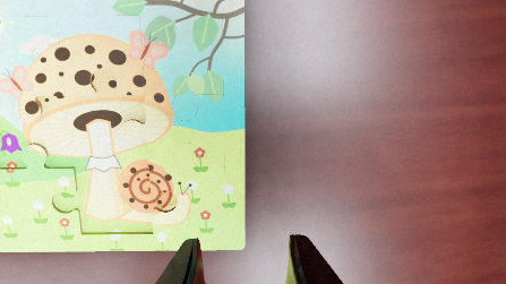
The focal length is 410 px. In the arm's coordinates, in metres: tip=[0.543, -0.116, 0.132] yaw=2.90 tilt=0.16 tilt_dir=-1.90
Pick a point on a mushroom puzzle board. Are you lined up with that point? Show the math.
Mushroom puzzle board: at (119, 208)
Going straight down, the gripper lands at: (234, 103)
Error right in the picture ≈ -0.068 m
Error up in the picture ≈ -0.058 m
Picture right, in the arm's axes = (cos(yaw), sin(yaw)) = (cos(2.90), sin(2.90)) = (-0.971, 0.239)
Picture up, in the arm's axes = (-sin(yaw), cos(yaw)) = (-0.239, -0.971)
Move = error right · picture right + error up · picture up = -0.068 · (-0.971, 0.239) + (-0.058) · (-0.239, -0.971) = (0.080, 0.040) m
Target = tip + move = (0.543, -0.116) + (0.080, 0.040) = (0.623, -0.076) m
Distance to move = √(0.080² + 0.040²) = 0.089 m
Lined up (within 0.02 m)? 0.089 ≥ 0.02, so no
